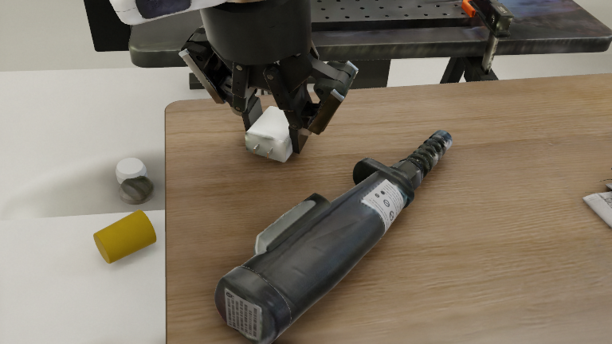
sensor-to-white charger @ <276, 146> distance: 46 centimetres.
sensor-to-spot at pixel <147, 319> distance: 116 centimetres.
sensor-to-spot at pixel <233, 41> distance: 35 centimetres.
sensor-to-spot at pixel <198, 227> distance: 41 centimetres.
